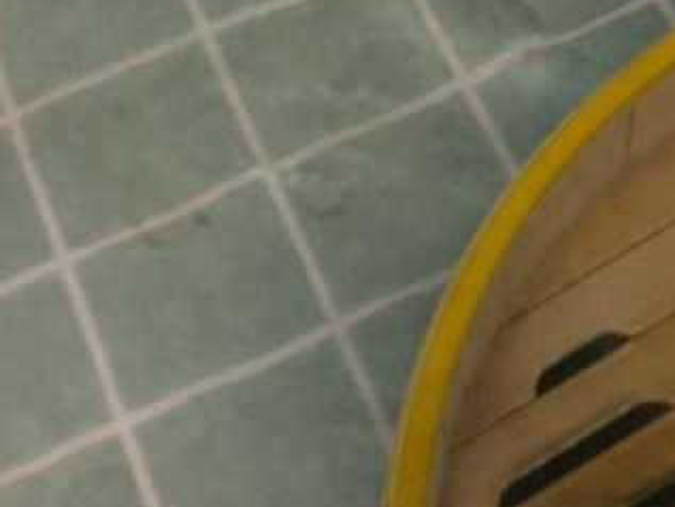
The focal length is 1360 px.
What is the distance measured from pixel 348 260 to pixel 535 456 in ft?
0.217

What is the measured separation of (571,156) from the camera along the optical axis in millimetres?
217

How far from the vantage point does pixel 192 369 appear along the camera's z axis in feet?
0.922

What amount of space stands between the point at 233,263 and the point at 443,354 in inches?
3.60

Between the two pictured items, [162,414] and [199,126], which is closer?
[162,414]

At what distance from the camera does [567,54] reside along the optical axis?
0.295m

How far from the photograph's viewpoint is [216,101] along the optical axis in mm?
303

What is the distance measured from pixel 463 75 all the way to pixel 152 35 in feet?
0.238

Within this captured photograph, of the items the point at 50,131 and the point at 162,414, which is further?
the point at 50,131

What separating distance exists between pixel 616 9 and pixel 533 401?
102mm

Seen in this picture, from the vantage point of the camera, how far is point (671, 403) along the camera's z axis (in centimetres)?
23.9

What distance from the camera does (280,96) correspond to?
0.301 metres

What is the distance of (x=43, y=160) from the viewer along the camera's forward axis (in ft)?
0.994

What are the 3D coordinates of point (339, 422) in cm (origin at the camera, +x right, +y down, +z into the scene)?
(0.0, 3.4, 27.3)

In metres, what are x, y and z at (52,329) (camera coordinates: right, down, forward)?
(-0.060, 0.016, 0.288)

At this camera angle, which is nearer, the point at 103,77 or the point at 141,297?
the point at 141,297

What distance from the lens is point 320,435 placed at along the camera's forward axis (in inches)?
10.74

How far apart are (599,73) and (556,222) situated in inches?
2.43

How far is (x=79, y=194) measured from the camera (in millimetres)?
299

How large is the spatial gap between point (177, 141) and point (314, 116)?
0.101ft

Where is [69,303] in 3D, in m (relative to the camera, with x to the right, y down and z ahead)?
(-0.057, 0.010, 0.290)
